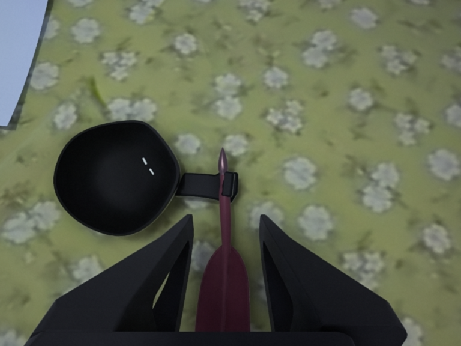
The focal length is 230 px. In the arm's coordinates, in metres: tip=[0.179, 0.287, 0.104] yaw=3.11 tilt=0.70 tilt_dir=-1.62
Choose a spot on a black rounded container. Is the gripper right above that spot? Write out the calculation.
Black rounded container: at (103, 172)
Spot straight below the gripper: (226, 222)
Error right in the image ≈ -0.082 m
Error up in the image ≈ 0.032 m
Image right, in the arm's axes = (cos(yaw), sin(yaw)) = (cos(3.11), sin(3.11)) = (-1.000, 0.032)
Image up, in the arm's axes = (-sin(yaw), cos(yaw)) = (-0.032, -1.000)
Move = error right × image right + error up × image up = -0.082 × (-1.000, 0.032) + 0.032 × (-0.032, -1.000) = (0.081, -0.035) m
New position = tip + move = (0.179, 0.287) + (0.081, -0.035) = (0.260, 0.252) m
Distance to move = √(0.081² + (-0.035)²) = 0.088 m
Lined up (within 0.02 m)? 0.088 ≥ 0.02, so no
